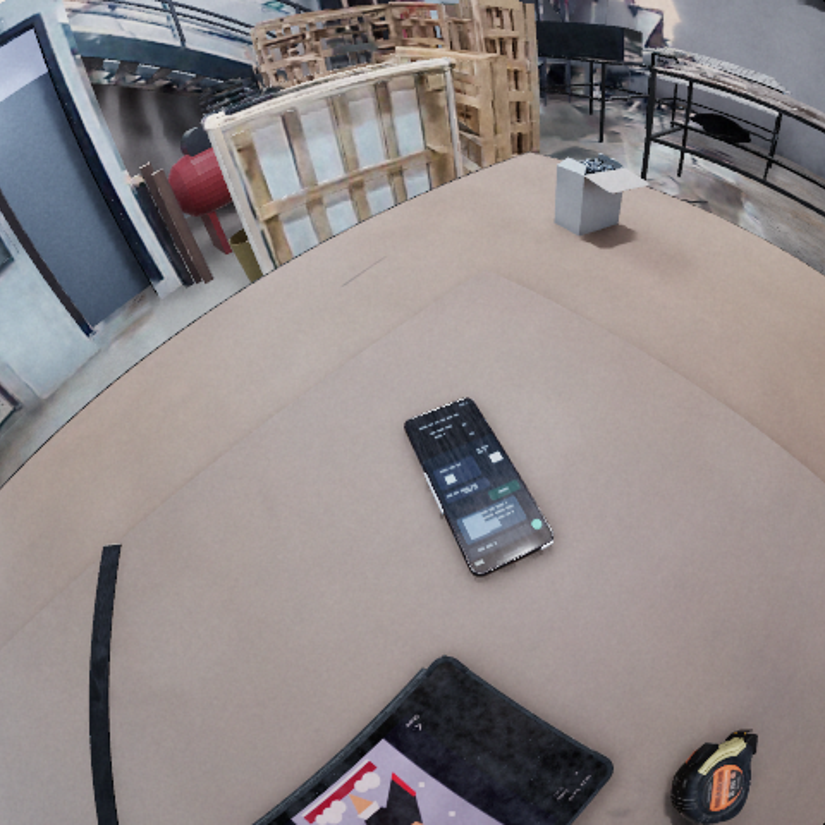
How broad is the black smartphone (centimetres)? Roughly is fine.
8 cm

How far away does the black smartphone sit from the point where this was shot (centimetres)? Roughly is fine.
34 cm

